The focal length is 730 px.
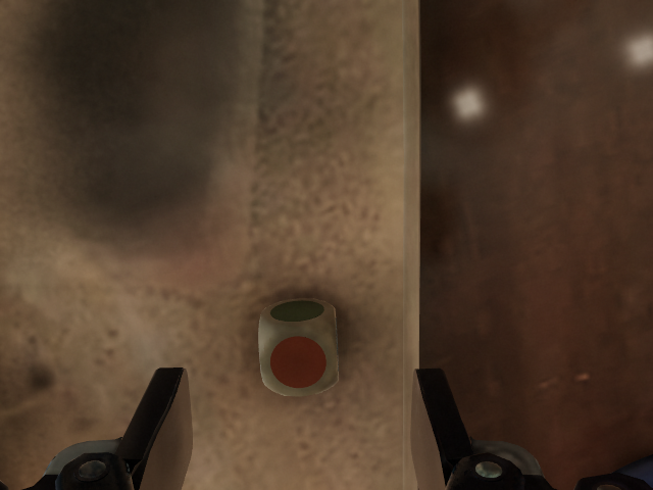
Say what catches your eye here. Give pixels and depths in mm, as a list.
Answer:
- colour die (308,349): 192 mm

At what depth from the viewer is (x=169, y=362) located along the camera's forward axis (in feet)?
0.716

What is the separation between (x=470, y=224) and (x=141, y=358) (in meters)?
0.105

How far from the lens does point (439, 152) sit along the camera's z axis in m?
0.207

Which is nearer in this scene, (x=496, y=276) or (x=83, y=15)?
(x=83, y=15)

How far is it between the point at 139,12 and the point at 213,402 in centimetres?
11.4

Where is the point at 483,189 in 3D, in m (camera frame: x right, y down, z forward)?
(0.045, -0.016, 0.210)

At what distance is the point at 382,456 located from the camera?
227 mm

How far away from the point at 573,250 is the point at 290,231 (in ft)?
0.274

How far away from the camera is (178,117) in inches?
7.79

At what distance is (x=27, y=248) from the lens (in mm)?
209

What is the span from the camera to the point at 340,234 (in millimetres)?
207

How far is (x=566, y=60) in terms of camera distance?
0.655ft

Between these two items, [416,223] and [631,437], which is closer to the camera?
[416,223]

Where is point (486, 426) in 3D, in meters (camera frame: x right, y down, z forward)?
(0.050, 0.057, 0.231)

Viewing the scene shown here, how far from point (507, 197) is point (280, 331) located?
3.00 inches

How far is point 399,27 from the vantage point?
0.191 meters
